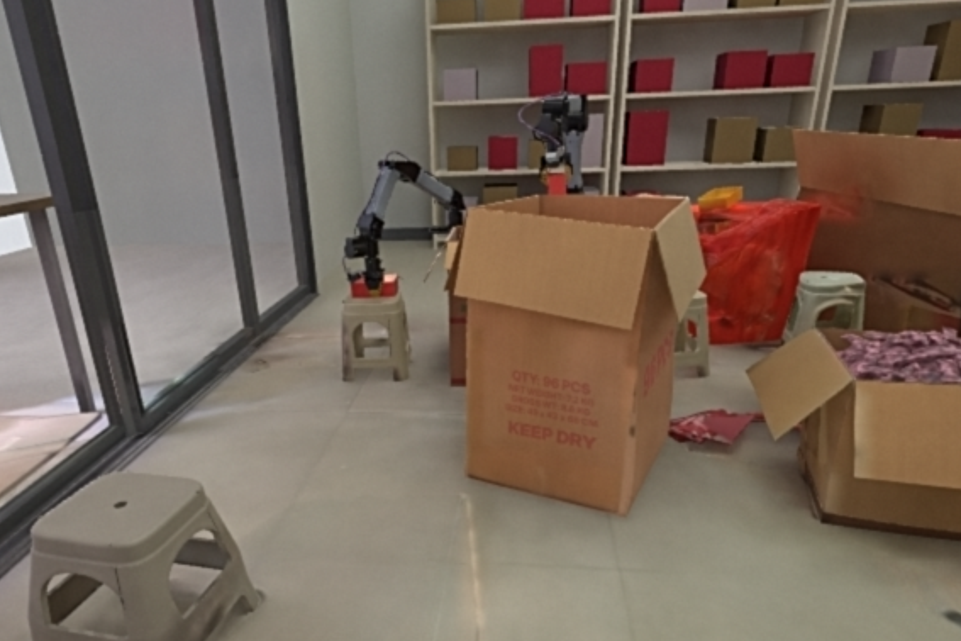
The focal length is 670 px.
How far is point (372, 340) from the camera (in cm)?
270.6
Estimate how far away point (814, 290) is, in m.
2.454
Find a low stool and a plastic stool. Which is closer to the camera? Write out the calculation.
Low stool: pixel (387, 314), depth ~ 241.8 cm
Plastic stool: pixel (127, 526), depth ~ 111.1 cm
Comparison: 111.1 < 241.8
Answer: plastic stool
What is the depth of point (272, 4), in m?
3.221
